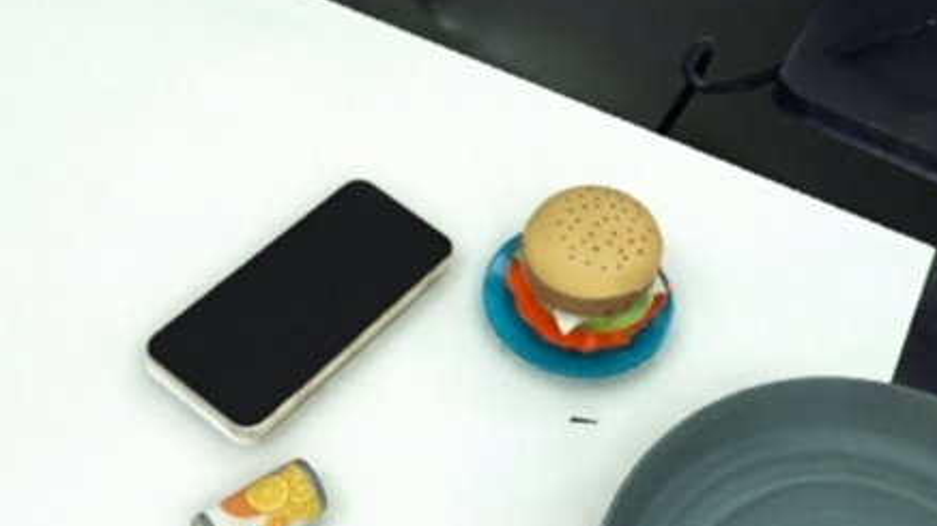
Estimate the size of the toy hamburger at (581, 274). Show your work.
True size ≈ 8.2 cm
Endpoints: (531, 326), (648, 208)
Apparent size = √((648 − 531)² + (326 − 208)²) = 166 px
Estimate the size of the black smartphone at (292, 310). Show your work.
True size ≈ 14.9 cm
Endpoints: (189, 404), (406, 208)
Apparent size = √((406 − 189)² + (404 − 208)²) = 292 px
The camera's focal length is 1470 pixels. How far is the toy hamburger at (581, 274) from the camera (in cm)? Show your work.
Distance = focal length × true size / apparent size = 1470 × 8.2 / 166 = 72.6 cm
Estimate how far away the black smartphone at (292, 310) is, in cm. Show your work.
Distance = focal length × true size / apparent size = 1470 × 14.9 / 292 = 75.0 cm
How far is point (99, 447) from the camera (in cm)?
65.6
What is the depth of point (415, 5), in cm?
196.0
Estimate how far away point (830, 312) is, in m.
0.787
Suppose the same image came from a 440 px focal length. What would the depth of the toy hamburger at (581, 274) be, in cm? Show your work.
Distance = focal length × true size / apparent size = 440 × 8.2 / 166 = 21.7 cm
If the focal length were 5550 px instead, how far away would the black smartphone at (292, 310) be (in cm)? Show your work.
Distance = focal length × true size / apparent size = 5550 × 14.9 / 292 = 283.2 cm
